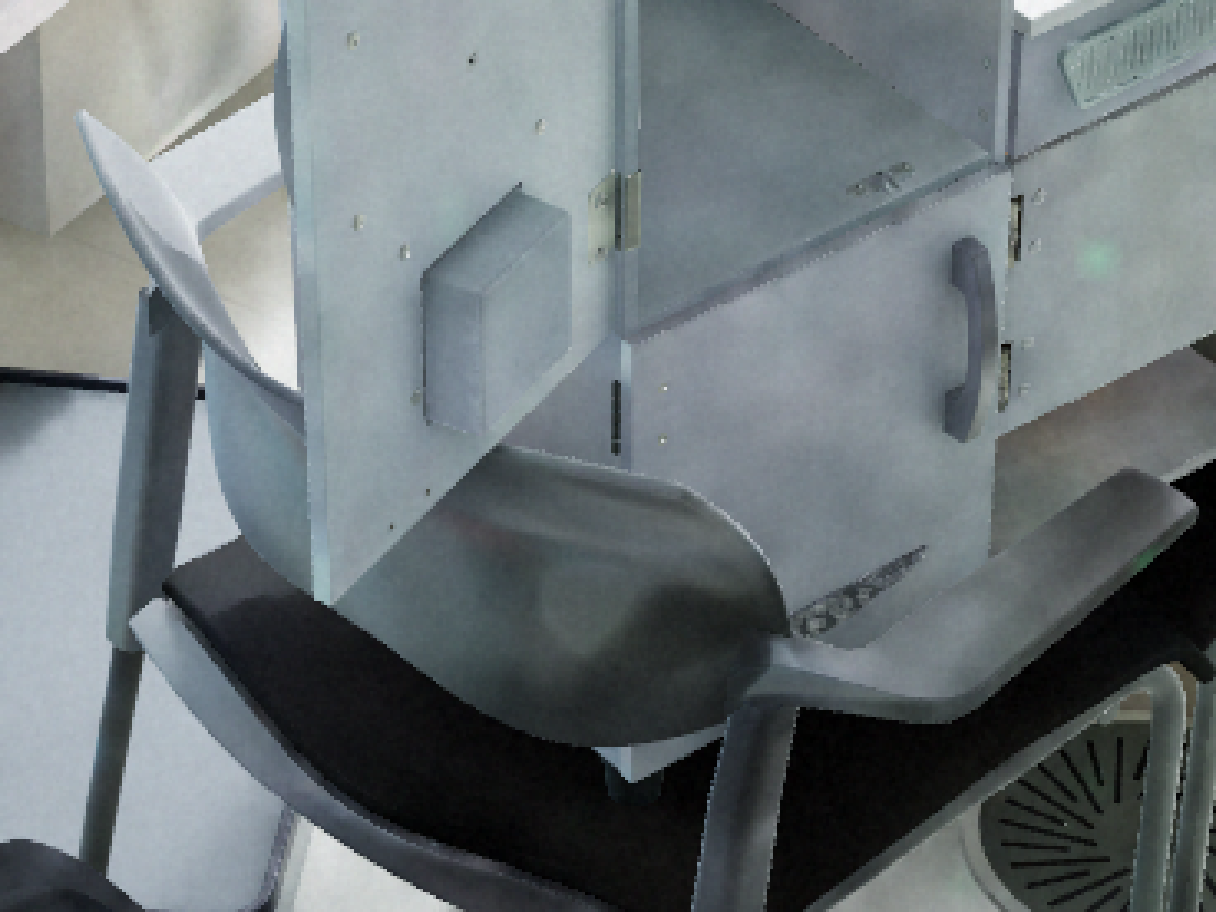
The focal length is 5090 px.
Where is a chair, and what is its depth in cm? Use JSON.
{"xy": [447, 698], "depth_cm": 285.3}
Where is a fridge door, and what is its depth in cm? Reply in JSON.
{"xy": [408, 292], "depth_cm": 232.4}
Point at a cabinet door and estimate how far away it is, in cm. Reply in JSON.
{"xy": [1135, 203], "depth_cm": 274.5}
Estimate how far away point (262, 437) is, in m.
2.701
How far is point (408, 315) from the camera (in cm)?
233.2
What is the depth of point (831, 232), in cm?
260.1
